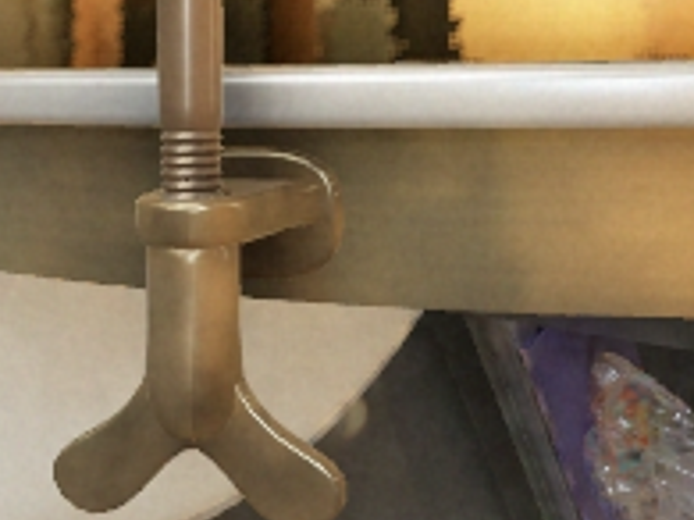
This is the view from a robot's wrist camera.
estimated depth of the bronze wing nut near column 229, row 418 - 127 mm
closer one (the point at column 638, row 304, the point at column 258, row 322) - The point at column 638, row 304
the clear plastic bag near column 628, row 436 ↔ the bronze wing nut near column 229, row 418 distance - 1176 mm
